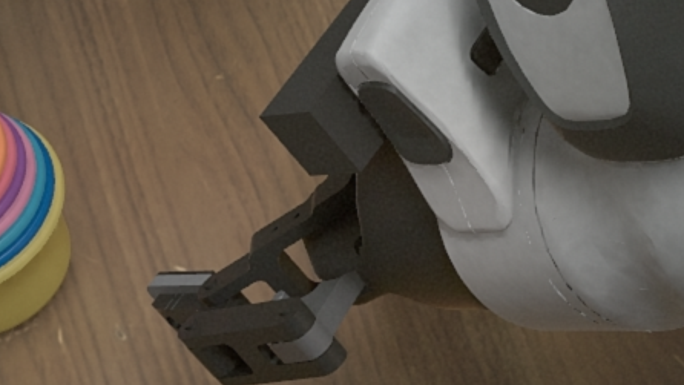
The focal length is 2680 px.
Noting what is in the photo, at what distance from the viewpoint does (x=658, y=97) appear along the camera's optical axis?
26.69 inches

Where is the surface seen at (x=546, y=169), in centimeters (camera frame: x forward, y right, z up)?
(74.8, 5.7, 0.6)

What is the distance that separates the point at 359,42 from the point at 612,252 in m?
0.09

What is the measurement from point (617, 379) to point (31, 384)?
225 millimetres

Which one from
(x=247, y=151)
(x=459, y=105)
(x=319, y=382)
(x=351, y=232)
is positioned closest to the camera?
(x=459, y=105)

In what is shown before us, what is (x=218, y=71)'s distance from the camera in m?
1.10

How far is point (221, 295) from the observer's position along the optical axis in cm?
87.6

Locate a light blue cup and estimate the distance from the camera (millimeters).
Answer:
(8, 238), 996 millimeters

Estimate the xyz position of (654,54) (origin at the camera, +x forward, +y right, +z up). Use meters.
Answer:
(0.673, 0.078, 0.035)

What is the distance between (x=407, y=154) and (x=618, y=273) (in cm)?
7.3

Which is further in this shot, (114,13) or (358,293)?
(114,13)

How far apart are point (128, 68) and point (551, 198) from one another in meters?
0.39

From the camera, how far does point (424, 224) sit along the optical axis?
803 millimetres

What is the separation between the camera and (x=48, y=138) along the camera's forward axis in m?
1.09

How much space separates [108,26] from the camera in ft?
3.68

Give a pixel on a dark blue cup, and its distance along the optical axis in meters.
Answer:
(49, 167), 1.018 meters

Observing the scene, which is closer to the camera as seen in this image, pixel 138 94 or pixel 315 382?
pixel 315 382

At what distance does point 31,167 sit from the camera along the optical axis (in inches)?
39.65

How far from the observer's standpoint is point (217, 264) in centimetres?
103.9
